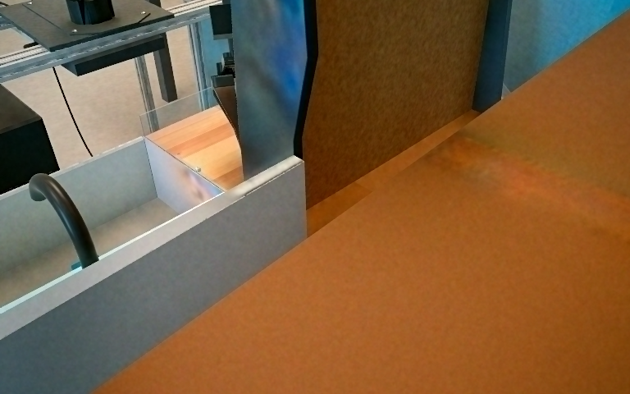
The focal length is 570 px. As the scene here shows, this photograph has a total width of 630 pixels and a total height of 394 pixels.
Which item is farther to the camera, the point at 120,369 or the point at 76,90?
the point at 76,90

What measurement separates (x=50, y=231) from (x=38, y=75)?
171.4 cm

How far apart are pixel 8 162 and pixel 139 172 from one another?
38.8cm

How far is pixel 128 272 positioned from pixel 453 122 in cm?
47.0

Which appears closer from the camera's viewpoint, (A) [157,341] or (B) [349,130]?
(A) [157,341]

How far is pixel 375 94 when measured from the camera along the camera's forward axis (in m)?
0.57

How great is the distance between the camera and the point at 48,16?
0.84 meters

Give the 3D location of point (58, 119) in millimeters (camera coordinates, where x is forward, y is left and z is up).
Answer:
(1851, 838, 253)

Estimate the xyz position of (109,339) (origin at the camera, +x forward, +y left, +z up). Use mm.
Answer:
(393, 143, -99)

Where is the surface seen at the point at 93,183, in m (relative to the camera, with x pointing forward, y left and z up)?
(0.673, 0.264, 0.016)

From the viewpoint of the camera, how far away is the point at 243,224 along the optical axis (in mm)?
446

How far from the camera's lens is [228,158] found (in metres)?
0.66

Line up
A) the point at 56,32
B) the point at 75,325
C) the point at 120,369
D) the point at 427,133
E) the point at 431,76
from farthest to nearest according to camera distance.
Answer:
the point at 56,32 → the point at 427,133 → the point at 431,76 → the point at 120,369 → the point at 75,325

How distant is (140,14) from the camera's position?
84.2 centimetres

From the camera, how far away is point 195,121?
0.72 metres

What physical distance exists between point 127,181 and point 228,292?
304 mm

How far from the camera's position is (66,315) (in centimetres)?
35.8

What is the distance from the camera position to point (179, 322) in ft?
1.44

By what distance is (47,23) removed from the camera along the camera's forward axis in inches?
32.59

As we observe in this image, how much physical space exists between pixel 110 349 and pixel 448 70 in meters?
0.47

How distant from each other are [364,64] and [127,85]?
1.69 m

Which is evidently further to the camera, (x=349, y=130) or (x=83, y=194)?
(x=83, y=194)

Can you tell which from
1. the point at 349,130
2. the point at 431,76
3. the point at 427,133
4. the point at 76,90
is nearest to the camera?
the point at 349,130
